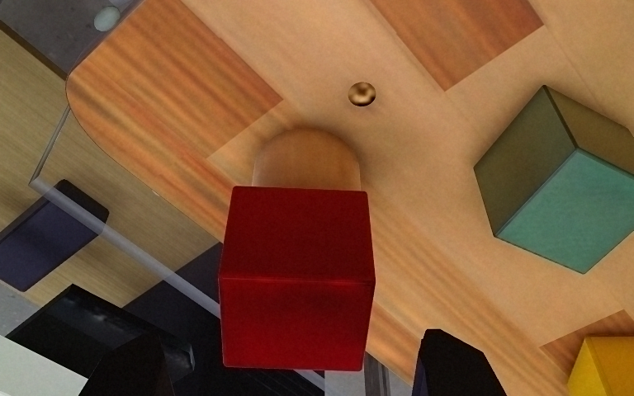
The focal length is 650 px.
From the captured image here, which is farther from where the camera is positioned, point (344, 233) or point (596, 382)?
point (596, 382)

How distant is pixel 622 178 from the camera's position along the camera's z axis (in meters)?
0.145

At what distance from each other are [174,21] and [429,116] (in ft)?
0.223

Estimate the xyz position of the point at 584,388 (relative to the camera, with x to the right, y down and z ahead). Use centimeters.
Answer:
(9.2, 6.6, 22.4)

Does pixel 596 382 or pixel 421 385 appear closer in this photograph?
pixel 421 385

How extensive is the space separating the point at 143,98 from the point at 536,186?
0.099m

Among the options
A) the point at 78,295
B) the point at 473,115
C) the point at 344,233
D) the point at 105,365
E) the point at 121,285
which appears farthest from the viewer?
the point at 121,285

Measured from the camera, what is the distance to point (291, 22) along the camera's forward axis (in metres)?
0.153

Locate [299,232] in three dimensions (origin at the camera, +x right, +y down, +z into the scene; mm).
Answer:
(-4, 7, 134)

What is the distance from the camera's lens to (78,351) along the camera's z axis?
273 millimetres

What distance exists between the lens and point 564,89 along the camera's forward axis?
163mm

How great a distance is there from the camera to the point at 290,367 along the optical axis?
0.462ft

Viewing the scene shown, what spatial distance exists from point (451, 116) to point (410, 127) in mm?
11

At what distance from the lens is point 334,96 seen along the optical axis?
16.5cm

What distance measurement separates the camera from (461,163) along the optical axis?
178mm

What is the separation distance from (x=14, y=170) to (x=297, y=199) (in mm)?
580

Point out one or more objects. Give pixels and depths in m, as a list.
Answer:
- red cube (322, 273): 0.125 m
- green cube (565, 203): 0.150 m

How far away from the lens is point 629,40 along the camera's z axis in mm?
155
